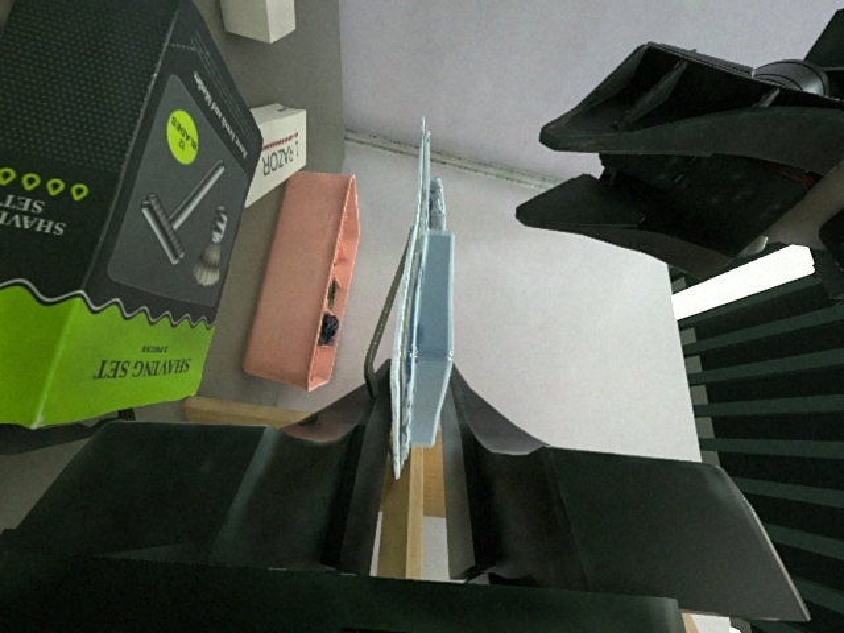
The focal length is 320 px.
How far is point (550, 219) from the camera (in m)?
0.188
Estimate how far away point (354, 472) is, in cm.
7.0
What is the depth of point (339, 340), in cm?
65.4
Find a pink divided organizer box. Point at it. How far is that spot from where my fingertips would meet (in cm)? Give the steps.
Where the fingertips would meet: at (420, 358), depth: about 14.4 cm
Pink divided organizer box: at (277, 336), depth: about 39.8 cm
Forward = object depth - fingertip depth = 39.8 - 14.4 = 25.4 cm
Right of the fingertips: about -18.0 cm
Down from the fingertips: about 0.7 cm
Straight-line distance = sqrt(forward^2 + right^2 + down^2) = sqrt(25.4^2 + (-18.0)^2 + 0.7^2) = 31.1 cm
